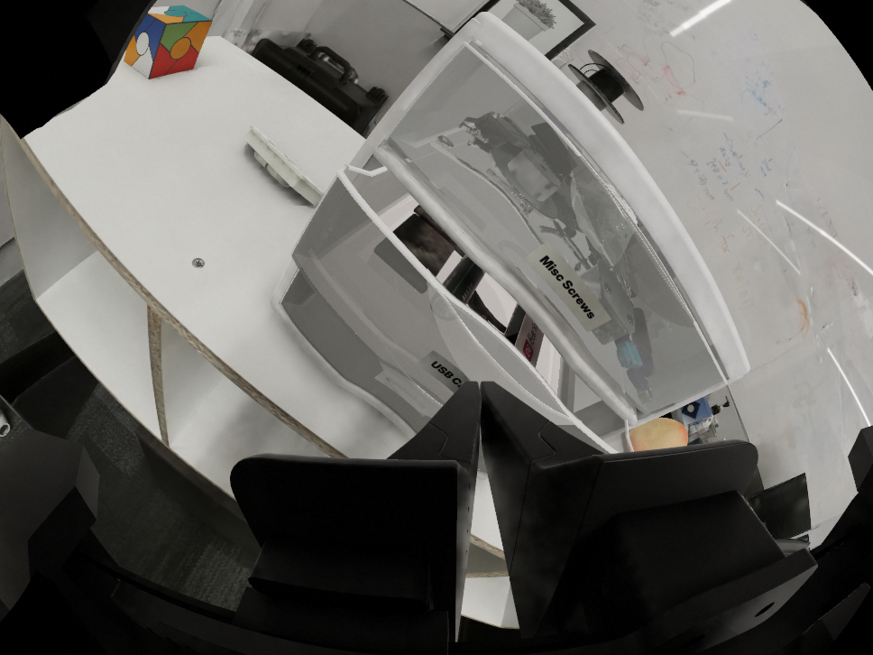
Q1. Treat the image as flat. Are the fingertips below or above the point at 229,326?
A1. below

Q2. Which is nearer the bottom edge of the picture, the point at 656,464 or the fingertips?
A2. the point at 656,464

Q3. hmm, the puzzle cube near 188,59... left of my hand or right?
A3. left

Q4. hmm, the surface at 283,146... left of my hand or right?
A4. left

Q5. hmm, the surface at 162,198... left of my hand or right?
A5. left

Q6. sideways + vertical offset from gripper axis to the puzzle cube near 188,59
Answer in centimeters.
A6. left by 25.7, up by 24.3

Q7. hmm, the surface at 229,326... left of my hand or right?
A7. left

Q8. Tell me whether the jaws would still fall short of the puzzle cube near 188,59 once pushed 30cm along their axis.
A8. no

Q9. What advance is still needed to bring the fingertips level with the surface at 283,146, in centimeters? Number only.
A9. 19.9

